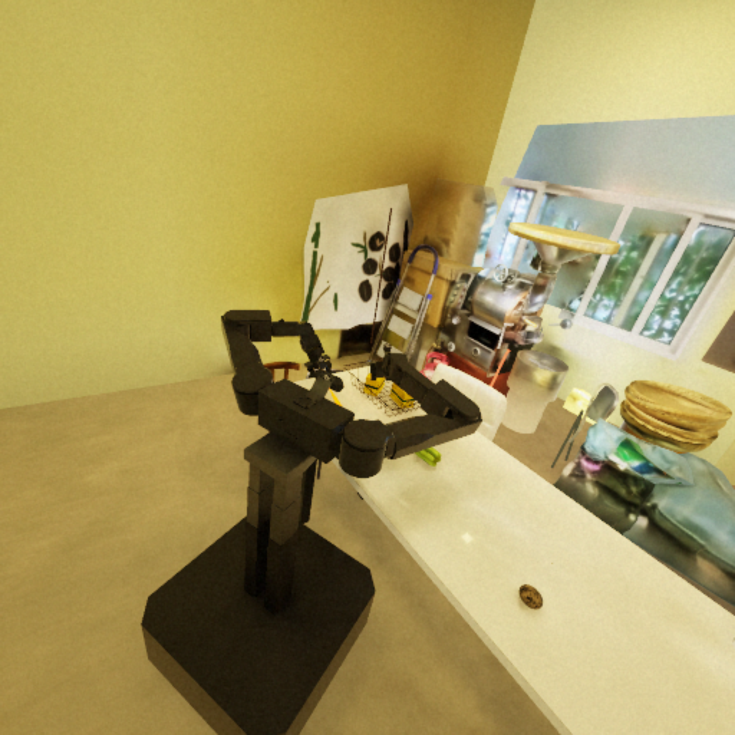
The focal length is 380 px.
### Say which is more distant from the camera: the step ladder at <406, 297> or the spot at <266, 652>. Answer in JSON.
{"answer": "step ladder at <406, 297>"}

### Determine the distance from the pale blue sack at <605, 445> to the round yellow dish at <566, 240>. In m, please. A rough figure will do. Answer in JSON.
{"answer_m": 1.2}

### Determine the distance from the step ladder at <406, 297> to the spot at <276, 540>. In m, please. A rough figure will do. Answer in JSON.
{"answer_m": 2.5}

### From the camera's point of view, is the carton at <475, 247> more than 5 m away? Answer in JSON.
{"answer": false}

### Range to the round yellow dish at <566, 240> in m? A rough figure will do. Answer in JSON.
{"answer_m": 2.1}

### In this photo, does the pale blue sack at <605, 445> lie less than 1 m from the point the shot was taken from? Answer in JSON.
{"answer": false}

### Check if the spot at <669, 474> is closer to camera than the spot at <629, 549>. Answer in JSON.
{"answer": false}

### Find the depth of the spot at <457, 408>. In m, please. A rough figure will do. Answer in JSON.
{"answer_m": 1.2}

